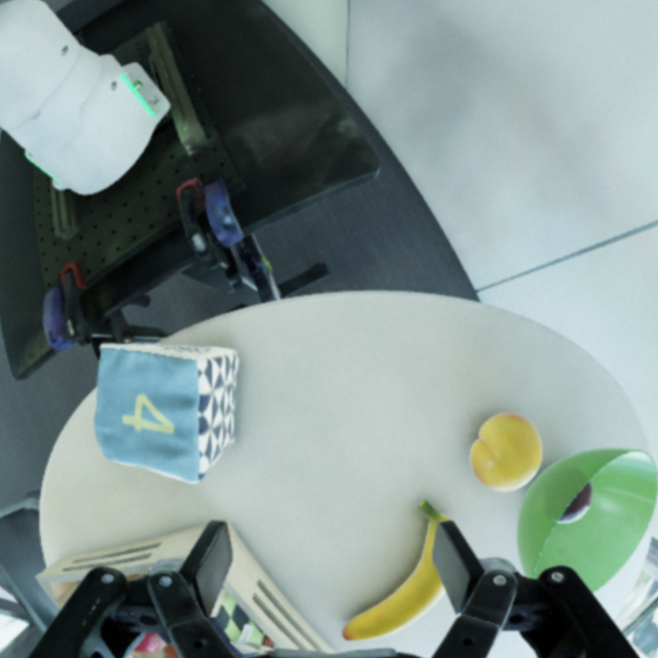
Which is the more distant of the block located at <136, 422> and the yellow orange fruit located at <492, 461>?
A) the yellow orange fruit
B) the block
A
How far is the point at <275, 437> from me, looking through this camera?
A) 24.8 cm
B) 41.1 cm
A
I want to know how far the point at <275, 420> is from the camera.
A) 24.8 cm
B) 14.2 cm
A
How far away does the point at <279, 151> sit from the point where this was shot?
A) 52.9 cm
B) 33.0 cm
B
